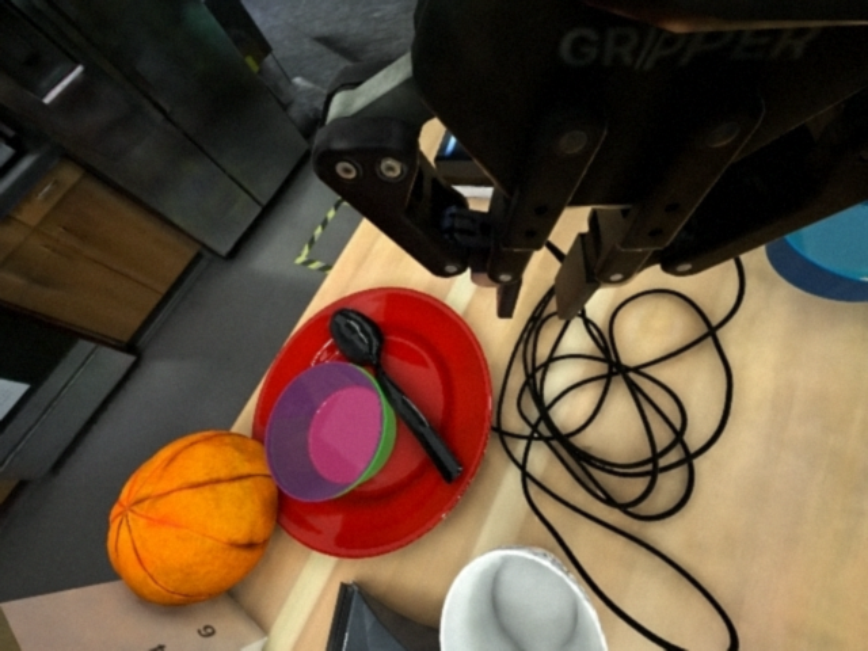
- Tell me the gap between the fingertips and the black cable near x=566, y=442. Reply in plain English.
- 16.7 cm from the fingertips.
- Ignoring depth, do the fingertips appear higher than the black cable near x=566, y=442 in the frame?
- Yes.
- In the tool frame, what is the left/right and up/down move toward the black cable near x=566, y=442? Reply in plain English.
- The gripper should go 4.8 cm right and 5.3 cm down.
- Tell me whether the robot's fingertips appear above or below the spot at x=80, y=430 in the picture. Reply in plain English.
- In the picture, the robot's fingertips are above the spot at x=80, y=430.
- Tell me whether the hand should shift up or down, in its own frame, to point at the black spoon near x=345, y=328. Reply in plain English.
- For pointing at the black spoon near x=345, y=328, the required vertical shift in the gripper frame is up.
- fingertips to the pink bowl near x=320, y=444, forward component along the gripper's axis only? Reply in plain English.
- That'd be 21.5 cm.
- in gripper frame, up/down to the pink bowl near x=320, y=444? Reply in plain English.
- Go 4.9 cm down.
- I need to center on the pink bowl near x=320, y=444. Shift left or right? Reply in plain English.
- Confirmed: left.
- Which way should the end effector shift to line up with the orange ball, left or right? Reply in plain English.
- The answer is left.
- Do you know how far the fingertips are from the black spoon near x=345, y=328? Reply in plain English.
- Close to 26.4 cm.
